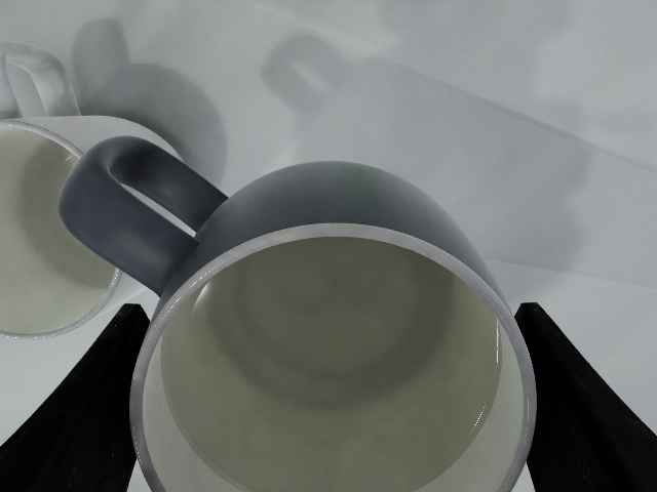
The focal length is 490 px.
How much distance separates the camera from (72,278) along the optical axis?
0.854ft

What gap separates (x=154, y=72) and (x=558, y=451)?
0.246m

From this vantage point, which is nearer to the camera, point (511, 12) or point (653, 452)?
point (653, 452)

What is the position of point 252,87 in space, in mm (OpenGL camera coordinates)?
(-40, 83, -255)

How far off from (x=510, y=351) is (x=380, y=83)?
0.188m

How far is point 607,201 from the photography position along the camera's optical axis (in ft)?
0.881

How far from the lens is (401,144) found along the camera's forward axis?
0.262m

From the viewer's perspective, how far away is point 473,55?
25.2 centimetres

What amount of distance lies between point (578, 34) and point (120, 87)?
9.40 inches

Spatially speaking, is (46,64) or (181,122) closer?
(46,64)

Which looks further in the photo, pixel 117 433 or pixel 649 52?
pixel 649 52

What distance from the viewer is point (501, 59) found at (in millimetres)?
253

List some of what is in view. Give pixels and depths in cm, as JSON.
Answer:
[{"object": "dark gray mug", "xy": [345, 286], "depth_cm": 11.2}]

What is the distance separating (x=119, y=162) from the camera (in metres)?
0.128

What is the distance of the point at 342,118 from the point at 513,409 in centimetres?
19.0

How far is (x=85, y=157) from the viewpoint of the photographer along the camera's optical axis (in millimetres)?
108

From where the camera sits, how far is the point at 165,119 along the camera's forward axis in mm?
259

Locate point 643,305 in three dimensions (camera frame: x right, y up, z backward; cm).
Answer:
(18.2, -3.5, -28.1)
